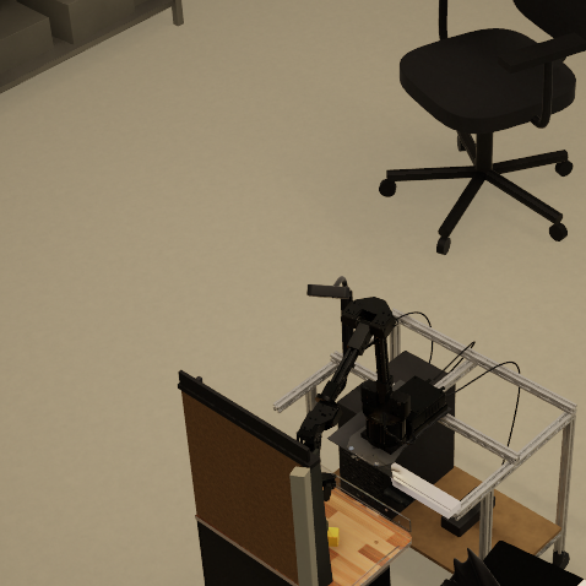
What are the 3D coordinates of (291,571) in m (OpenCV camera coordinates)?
(-0.004, 0.559, 3.175)

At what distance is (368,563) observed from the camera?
10.540ft

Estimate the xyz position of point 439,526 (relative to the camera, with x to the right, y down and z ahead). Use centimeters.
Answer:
(35.0, 55.9, 378.4)

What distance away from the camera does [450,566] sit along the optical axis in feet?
12.074

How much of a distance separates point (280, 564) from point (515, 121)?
76.87 inches

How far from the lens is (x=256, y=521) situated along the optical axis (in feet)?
10.413

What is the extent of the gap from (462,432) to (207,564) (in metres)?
0.631

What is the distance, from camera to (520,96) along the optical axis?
472.8 centimetres

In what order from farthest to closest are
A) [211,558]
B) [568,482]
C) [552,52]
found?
1. [552,52]
2. [568,482]
3. [211,558]

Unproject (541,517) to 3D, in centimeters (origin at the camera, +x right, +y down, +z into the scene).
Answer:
(59.5, 53.9, 378.9)

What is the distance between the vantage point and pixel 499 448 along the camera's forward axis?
3.441m

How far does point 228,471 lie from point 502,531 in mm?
896

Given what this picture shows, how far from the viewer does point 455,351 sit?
372.7cm

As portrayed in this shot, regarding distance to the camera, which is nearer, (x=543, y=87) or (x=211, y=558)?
(x=211, y=558)

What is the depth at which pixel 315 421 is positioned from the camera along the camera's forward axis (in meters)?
3.093

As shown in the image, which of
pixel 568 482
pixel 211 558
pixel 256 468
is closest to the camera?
pixel 256 468

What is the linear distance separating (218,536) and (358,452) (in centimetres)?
35.7

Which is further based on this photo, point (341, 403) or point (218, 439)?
point (341, 403)

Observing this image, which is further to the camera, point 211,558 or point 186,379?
point 211,558

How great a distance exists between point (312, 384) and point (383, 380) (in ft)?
1.217

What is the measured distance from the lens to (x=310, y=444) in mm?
3121

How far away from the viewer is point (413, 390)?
11.466 ft

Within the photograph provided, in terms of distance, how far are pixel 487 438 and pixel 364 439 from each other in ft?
0.884
